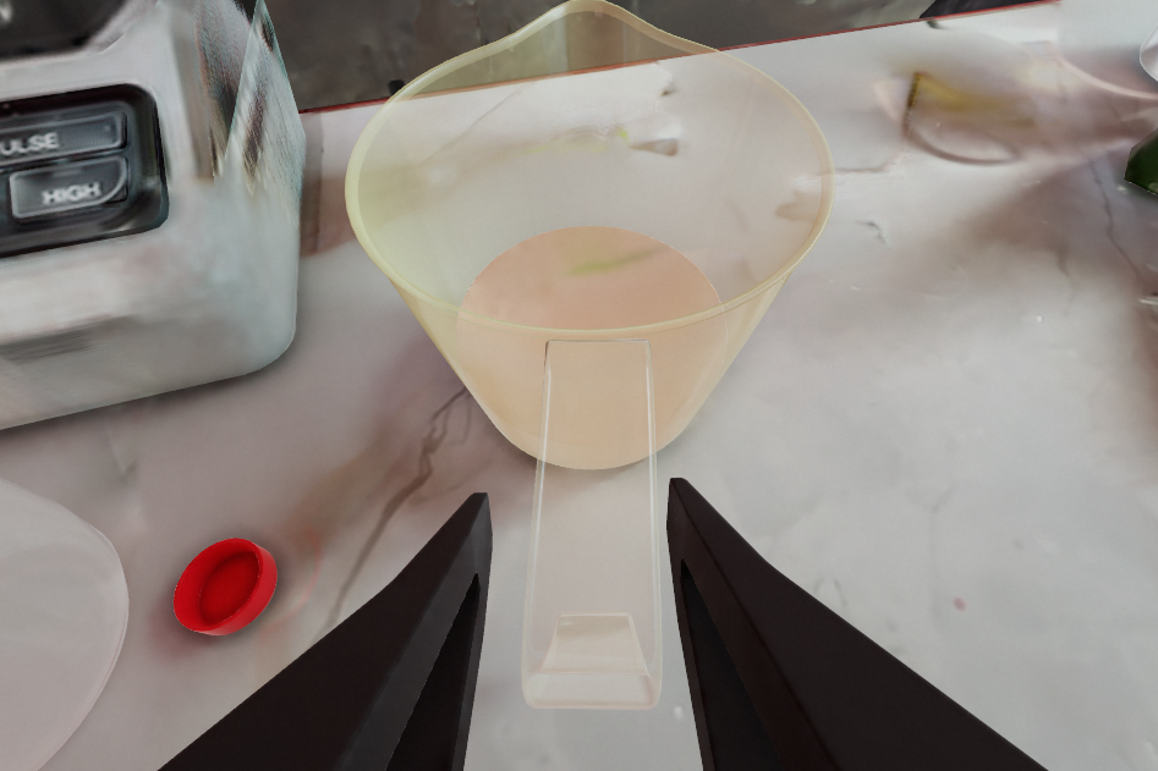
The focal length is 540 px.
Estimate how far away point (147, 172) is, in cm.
18.8
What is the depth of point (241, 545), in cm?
20.6
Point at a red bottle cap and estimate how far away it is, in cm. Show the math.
Location: (220, 593)
Opposite edges: (185, 568), (265, 607)
Apparent size = √((265 - 185)² + (607 - 568)²) = 89 px
Physical size ≈ 3.3 cm
Depth = focal length × physical size / apparent size = 540 × 3.3 / 89 = 20.0 cm
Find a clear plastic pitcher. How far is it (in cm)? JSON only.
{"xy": [514, 209], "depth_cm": 24.8}
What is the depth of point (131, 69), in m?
0.20
